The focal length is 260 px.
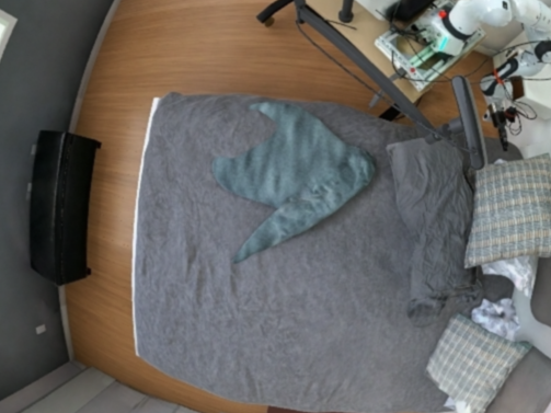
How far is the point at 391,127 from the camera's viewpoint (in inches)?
43.28

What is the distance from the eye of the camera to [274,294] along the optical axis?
3.690 feet

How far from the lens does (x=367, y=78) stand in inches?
59.61

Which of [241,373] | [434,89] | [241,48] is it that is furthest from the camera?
[241,48]

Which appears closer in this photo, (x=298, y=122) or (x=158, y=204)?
(x=298, y=122)

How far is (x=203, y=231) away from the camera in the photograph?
1211 mm

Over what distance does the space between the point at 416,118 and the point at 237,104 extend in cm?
88.7

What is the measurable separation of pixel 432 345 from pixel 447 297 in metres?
0.310

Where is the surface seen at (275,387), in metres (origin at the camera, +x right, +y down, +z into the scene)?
(-0.005, 0.948, 1.160)

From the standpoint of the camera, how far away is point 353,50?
0.475m

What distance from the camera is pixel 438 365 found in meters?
0.970

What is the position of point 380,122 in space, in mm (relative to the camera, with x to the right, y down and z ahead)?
(489, -387, 1113)

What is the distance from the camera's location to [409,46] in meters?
0.794

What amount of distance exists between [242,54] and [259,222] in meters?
1.245

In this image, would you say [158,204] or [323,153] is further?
[158,204]

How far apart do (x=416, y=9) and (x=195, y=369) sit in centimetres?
187.8

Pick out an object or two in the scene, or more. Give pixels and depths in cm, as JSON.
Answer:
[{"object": "patterned pillow", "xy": [458, 371], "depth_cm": 86.8}, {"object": "dark grey bed sheet", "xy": [213, 339], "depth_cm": 121.0}, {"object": "plaid pillow", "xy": [516, 216], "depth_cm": 74.0}, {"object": "dark grey bedding", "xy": [424, 193], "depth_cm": 93.9}, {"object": "teal blanket", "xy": [285, 172], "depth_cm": 107.9}]

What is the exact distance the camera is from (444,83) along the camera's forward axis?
1428 mm
